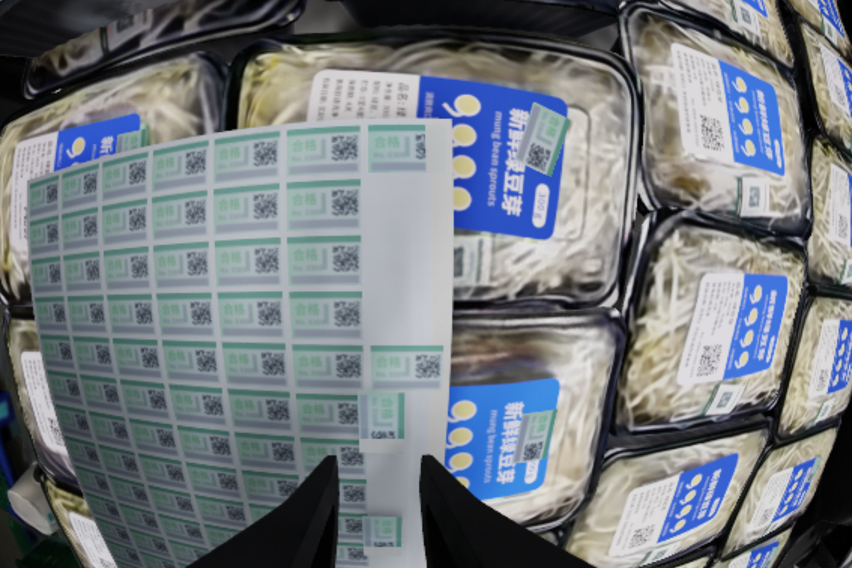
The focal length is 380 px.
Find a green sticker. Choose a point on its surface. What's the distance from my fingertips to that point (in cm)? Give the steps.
Where the fingertips would meet: pixel (379, 471), depth ≈ 10.8 cm
Green sticker: pixel (374, 438), depth ≈ 14.1 cm
Ahead = object depth - fingertip depth = 14.1 - 10.8 = 3.3 cm
Right of the fingertips ≈ -0.2 cm
Down from the fingertips ≈ 0.1 cm
Distance = √(ahead² + right² + down²) = √(3.3² + (-0.2)² + 0.1²) = 3.3 cm
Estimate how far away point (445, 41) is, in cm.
13.0
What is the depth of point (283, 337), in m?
0.137
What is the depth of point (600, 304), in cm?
16.4
